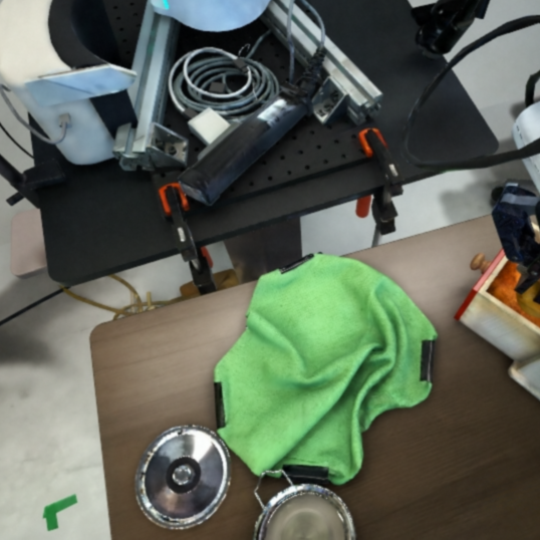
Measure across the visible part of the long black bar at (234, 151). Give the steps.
Real span ~ 23.4 cm
Edges: (187, 194), (319, 76)
Span in pixels = sqrt((319 - 187)**2 + (194 - 76)**2) = 177 px
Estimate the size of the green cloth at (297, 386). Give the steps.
Real span ~ 26.4 cm
Edges: (236, 454), (394, 282)
Span in pixels = sqrt((394 - 236)**2 + (454 - 282)**2) = 234 px
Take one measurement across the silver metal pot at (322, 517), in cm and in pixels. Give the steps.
Real span ~ 8.4 cm
Edges: (259, 504), (345, 504)
Span in pixels = 345 - 259 = 86 px
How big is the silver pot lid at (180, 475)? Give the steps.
Real span ~ 9.7 cm
Edges: (142, 456), (224, 497)
Span in pixels = sqrt((224 - 142)**2 + (497 - 456)**2) = 92 px
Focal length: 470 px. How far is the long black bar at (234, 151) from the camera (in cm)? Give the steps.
Distance = focal length * real span / span in pixels = 470 * 23.4 / 177 = 62.1 cm
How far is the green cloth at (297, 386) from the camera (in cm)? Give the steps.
Distance = focal length * real span / span in pixels = 470 * 26.4 / 234 = 53.0 cm
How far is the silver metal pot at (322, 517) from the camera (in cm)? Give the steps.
Distance = focal length * real span / span in pixels = 470 * 8.4 / 86 = 45.9 cm
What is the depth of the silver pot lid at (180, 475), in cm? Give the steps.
Distance = focal length * real span / span in pixels = 470 * 9.7 / 92 = 49.6 cm
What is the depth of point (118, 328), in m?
0.550
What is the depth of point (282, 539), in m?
0.465
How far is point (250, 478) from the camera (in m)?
0.488
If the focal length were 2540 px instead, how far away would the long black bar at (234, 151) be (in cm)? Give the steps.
Distance = focal length * real span / span in pixels = 2540 * 23.4 / 177 = 335.8 cm
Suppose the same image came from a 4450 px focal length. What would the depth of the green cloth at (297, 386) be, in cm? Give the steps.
Distance = focal length * real span / span in pixels = 4450 * 26.4 / 234 = 502.1 cm
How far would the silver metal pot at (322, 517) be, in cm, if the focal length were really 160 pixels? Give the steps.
Distance = focal length * real span / span in pixels = 160 * 8.4 / 86 = 15.6 cm
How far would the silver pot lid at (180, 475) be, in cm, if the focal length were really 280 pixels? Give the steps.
Distance = focal length * real span / span in pixels = 280 * 9.7 / 92 = 29.5 cm
